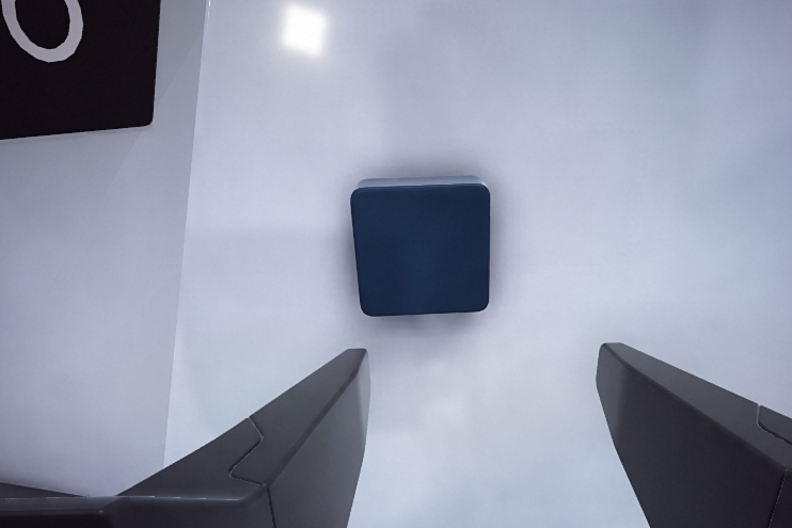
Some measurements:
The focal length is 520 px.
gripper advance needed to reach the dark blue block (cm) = 2.2
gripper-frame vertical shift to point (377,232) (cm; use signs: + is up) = 2.4
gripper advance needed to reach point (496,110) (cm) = 3.5
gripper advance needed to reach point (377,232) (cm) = 2.1
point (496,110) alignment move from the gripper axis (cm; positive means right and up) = (0.5, 5.0)
